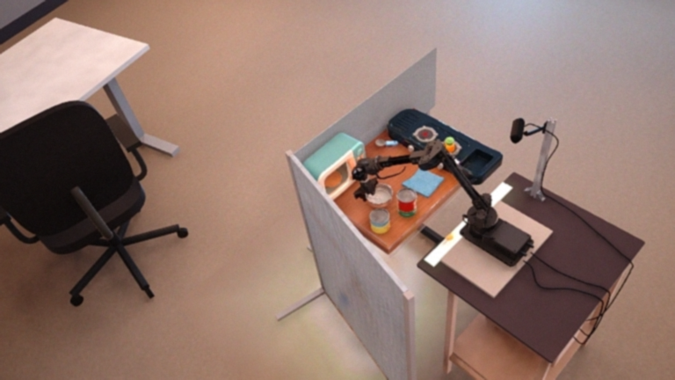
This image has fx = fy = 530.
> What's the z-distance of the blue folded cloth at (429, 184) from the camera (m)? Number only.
1.91
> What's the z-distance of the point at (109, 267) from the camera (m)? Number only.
2.75
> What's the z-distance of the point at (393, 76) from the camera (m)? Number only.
3.51
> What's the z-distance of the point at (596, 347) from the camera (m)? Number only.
2.18
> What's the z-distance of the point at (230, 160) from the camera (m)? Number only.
3.17
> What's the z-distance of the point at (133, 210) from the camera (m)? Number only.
2.37
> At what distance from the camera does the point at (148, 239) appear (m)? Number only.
2.73
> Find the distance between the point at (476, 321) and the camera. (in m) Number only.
2.13
